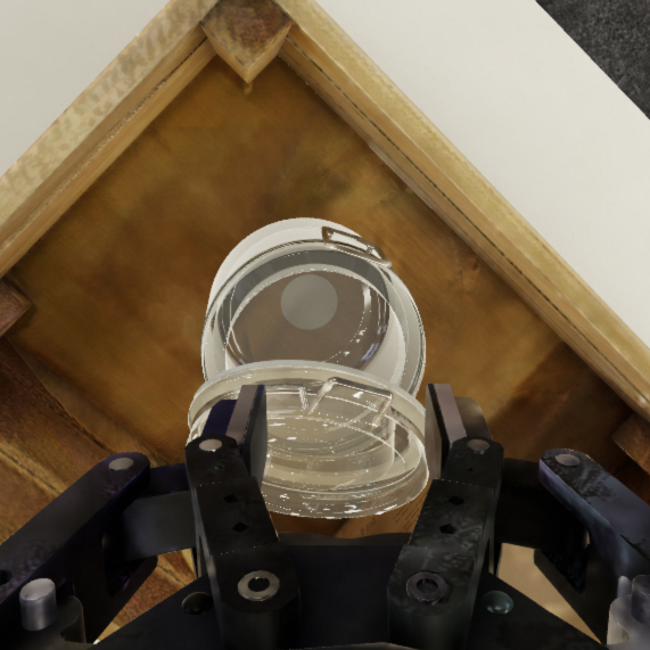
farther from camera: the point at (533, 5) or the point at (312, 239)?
the point at (533, 5)

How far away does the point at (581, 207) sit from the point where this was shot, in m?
0.394 m

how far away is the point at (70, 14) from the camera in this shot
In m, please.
0.338 m

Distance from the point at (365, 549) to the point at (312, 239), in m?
0.186 m

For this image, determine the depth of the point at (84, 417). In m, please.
0.374 m

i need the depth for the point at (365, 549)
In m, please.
0.136 m

